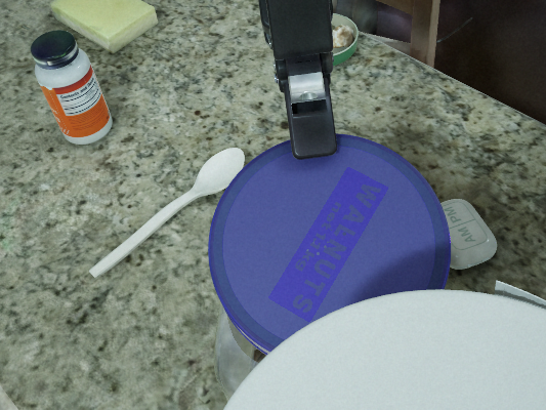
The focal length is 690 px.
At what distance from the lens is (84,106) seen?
63.7 cm

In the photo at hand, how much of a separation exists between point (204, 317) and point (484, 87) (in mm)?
1445

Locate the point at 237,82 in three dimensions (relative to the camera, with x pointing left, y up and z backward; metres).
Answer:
(0.037, 0.126, -0.708)

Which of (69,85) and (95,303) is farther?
(69,85)

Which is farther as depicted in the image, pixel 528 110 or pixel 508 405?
pixel 528 110

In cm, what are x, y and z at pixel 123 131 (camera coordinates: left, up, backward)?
(14.8, 7.2, -67.9)

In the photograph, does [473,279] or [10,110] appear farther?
[10,110]

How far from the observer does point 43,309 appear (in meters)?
0.556

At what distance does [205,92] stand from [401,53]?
20.5 centimetres

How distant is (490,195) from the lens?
58.3 cm

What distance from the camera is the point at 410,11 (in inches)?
47.48

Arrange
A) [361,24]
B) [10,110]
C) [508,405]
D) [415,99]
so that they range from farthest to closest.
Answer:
[361,24], [10,110], [415,99], [508,405]

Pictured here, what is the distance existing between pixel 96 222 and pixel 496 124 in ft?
1.218

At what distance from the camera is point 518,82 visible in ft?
5.573

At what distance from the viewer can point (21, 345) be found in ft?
1.760

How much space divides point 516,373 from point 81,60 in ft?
1.708

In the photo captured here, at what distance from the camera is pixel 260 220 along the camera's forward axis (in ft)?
1.083

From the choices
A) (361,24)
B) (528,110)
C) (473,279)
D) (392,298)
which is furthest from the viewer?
(361,24)

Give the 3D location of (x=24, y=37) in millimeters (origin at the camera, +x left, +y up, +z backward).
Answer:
(290, 195, -798)

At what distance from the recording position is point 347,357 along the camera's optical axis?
0.198 meters

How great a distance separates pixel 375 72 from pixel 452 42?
1.176 m

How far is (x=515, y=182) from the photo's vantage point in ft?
1.930

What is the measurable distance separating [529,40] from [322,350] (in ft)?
5.160
